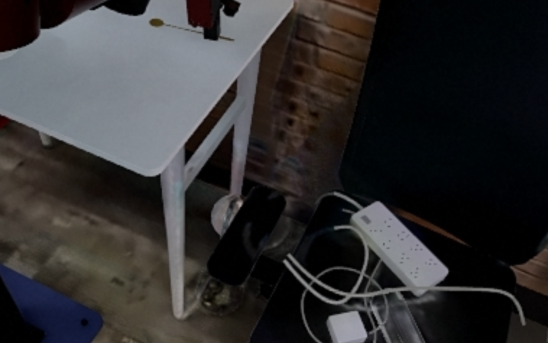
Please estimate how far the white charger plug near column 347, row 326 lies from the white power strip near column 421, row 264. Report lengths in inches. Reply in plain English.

Around 8.9 inches, point to point.

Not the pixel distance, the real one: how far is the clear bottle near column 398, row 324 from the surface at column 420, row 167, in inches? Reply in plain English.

It's about 13.7 inches.

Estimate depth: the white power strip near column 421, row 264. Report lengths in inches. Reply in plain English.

Roughly 43.1 inches.

